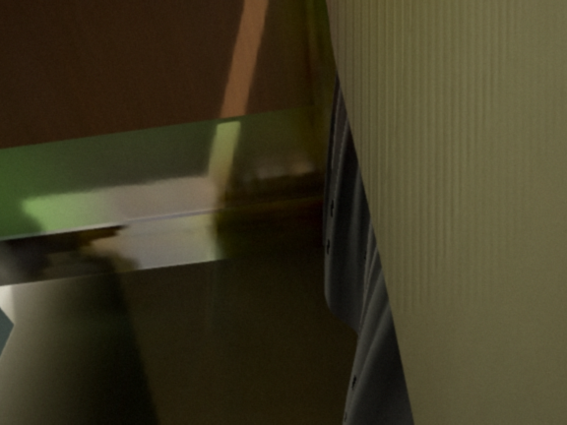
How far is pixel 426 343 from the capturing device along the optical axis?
5.92 inches

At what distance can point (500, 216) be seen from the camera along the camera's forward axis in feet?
0.34

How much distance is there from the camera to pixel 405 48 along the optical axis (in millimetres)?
173

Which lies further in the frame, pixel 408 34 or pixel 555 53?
pixel 408 34

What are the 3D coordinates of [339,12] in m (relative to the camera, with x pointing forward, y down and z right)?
(0.336, -0.134, 0.038)

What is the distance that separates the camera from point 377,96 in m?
0.22

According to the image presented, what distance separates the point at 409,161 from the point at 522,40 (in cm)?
7.8

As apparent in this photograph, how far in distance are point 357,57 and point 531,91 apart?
7.35 inches

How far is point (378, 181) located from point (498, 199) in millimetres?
117

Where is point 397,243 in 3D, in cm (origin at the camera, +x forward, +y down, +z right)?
(18.7, 1.2, 4.3)

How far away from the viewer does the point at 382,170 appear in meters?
0.21

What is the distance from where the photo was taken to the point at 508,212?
0.324ft

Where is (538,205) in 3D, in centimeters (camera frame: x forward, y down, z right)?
(8.7, -0.1, 4.5)

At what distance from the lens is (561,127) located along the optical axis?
81 mm

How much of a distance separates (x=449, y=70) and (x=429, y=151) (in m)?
0.03

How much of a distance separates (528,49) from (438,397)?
0.308 feet

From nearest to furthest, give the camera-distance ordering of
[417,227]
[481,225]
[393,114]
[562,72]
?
[562,72] < [481,225] < [417,227] < [393,114]

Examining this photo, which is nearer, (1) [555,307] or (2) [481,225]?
(1) [555,307]

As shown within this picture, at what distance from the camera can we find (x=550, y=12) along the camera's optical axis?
0.08 m

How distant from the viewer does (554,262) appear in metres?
0.08

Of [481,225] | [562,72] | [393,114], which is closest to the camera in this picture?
[562,72]

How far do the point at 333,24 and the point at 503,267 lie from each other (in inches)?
12.40
